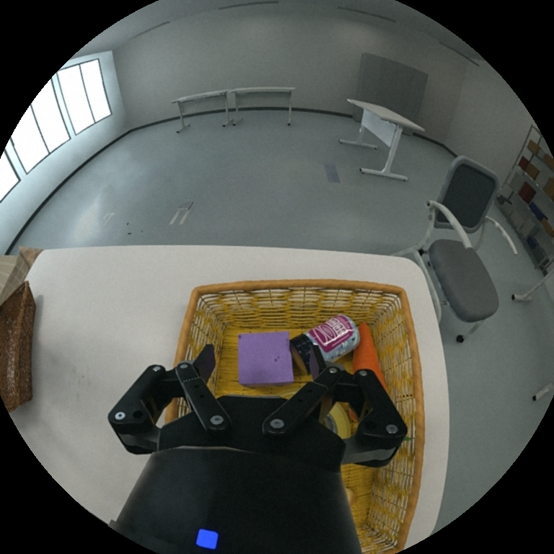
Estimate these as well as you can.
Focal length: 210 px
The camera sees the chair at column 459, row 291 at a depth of 66.2 cm.
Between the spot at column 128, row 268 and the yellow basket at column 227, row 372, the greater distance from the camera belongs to the spot at column 128, row 268.
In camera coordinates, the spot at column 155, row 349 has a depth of 27.0 cm.
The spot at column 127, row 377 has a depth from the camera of 23.9 cm.
